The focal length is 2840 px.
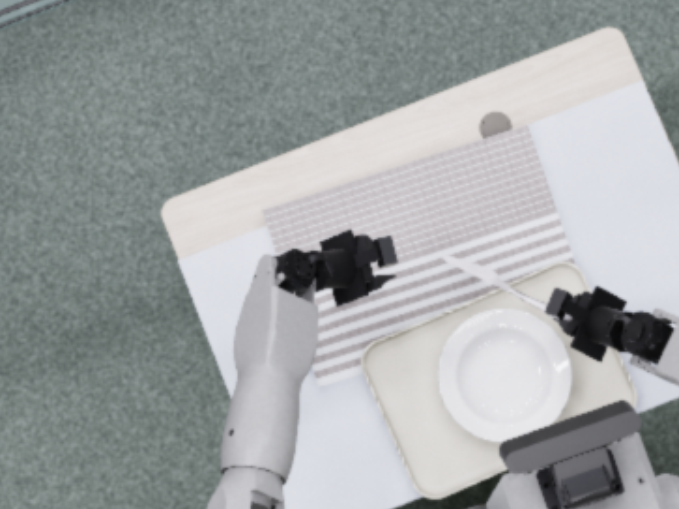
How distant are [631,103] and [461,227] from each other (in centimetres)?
33.8

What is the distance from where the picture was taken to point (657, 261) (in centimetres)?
451.5

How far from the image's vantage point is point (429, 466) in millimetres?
4462

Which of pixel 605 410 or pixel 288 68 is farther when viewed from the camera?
pixel 288 68

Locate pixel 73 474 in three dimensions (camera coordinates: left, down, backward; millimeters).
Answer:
(485, 401, -5157)

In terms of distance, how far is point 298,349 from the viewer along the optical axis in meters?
4.085

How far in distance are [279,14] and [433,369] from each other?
1.057 meters

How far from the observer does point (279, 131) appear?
525.7 centimetres

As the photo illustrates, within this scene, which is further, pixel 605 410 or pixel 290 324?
pixel 290 324

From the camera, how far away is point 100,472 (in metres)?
5.157

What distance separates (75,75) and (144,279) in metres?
0.407

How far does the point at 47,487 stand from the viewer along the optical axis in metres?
5.153

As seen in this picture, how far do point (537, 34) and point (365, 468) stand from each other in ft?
3.786

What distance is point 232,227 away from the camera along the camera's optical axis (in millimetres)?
4551

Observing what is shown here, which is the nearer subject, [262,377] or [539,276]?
[262,377]

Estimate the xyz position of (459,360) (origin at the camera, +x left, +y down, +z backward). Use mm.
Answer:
(-188, 166, -4459)

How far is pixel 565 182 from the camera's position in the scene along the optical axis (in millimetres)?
4537

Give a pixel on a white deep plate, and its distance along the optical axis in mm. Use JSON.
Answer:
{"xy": [496, 371], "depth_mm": 4475}
